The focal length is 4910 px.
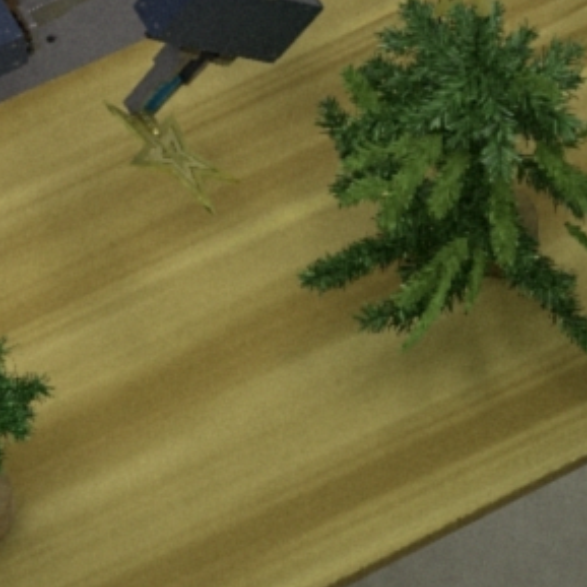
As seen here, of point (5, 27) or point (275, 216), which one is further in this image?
point (275, 216)

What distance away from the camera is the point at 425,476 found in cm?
441.7

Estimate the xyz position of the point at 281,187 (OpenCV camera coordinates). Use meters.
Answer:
(-0.011, -0.099, 4.591)

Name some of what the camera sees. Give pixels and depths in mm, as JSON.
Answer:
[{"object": "gold star ornament", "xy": [145, 122], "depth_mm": 4319}]

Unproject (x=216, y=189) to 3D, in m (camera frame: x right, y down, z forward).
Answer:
(-0.072, -0.097, 4.593)

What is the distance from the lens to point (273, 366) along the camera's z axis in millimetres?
4487

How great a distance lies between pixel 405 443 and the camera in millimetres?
4436

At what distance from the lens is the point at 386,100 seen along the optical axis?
4.400 meters

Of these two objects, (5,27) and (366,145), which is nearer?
(5,27)

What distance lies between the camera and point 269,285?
4.534m

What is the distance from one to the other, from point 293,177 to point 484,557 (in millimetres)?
758

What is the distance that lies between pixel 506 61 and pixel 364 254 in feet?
0.836

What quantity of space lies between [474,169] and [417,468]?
0.899 feet

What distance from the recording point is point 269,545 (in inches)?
172.73

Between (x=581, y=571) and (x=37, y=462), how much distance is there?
93.6cm

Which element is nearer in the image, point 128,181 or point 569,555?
point 128,181

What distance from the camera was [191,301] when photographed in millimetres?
4529

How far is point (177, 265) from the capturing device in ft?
14.931
